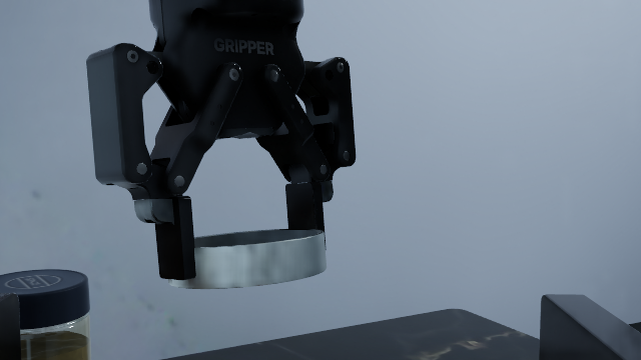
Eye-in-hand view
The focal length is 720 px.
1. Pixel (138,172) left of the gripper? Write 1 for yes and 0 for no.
1
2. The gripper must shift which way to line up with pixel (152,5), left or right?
That's left.
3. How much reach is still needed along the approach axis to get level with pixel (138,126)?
Close to 17.7 cm.
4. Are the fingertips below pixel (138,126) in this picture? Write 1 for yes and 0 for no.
1.
